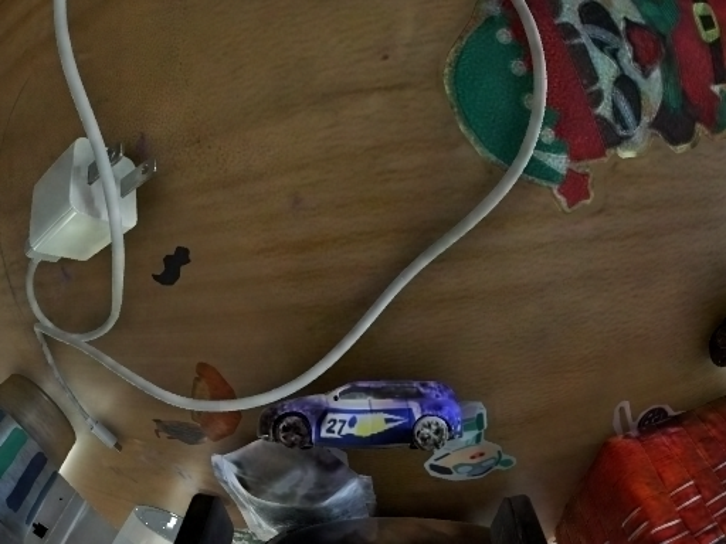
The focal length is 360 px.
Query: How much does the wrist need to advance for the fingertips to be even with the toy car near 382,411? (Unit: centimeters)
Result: 1.8 cm
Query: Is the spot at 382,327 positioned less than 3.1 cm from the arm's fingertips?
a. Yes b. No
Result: b
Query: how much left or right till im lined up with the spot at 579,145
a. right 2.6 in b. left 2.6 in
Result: a
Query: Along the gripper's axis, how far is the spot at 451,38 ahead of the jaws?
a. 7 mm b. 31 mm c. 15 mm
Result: b
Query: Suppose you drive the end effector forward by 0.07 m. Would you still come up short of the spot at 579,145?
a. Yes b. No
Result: b
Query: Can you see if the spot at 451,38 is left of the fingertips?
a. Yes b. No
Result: b
